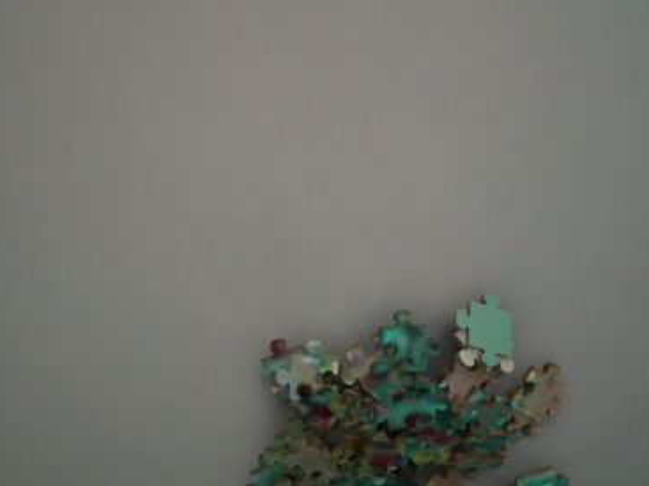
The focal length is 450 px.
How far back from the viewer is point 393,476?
0.134m

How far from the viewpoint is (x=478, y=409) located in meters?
0.126

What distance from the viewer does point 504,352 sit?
0.123 meters

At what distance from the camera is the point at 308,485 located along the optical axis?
126 millimetres

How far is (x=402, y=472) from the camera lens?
0.437ft

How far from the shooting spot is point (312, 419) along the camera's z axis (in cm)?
12.5

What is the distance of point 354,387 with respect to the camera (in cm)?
12.2
